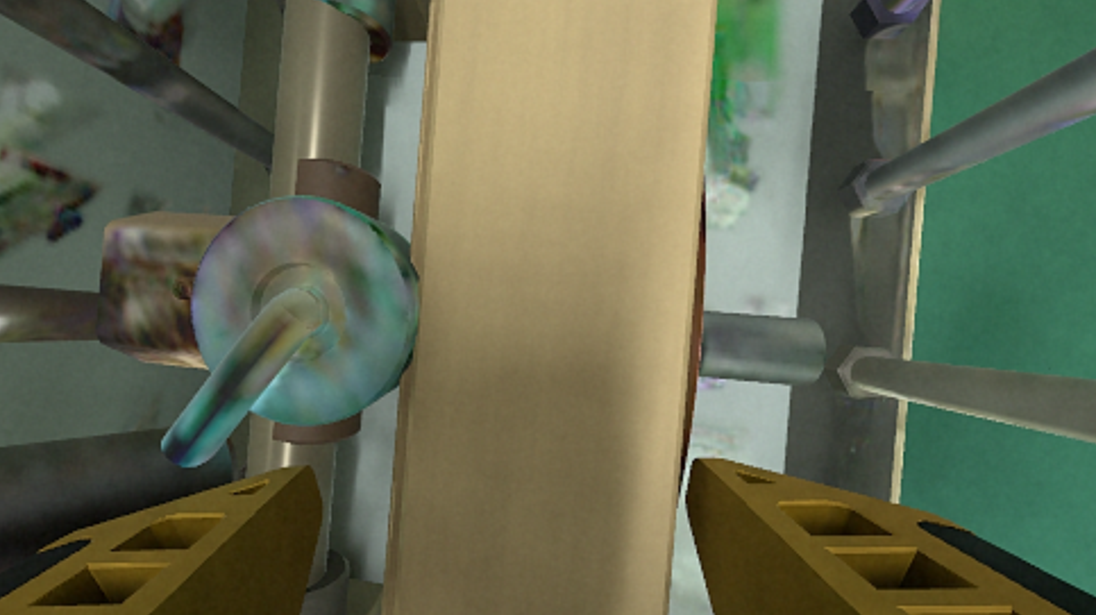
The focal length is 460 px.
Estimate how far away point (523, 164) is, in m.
0.09
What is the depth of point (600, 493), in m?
0.09
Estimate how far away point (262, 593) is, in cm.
7.3
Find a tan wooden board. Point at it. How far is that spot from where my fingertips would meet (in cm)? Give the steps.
Where the fingertips would meet: at (502, 478), depth ≈ 9.5 cm
Tan wooden board: at (527, 48), depth ≈ 9.3 cm
Ahead = object depth - fingertip depth = 9.3 - 9.5 = -0.2 cm
Right of the fingertips ≈ 0.5 cm
Down from the fingertips ≈ -8.7 cm
Total distance = √(ahead² + right² + down²) = √((-0.2)² + 0.5² + (-8.7)²) = 8.7 cm
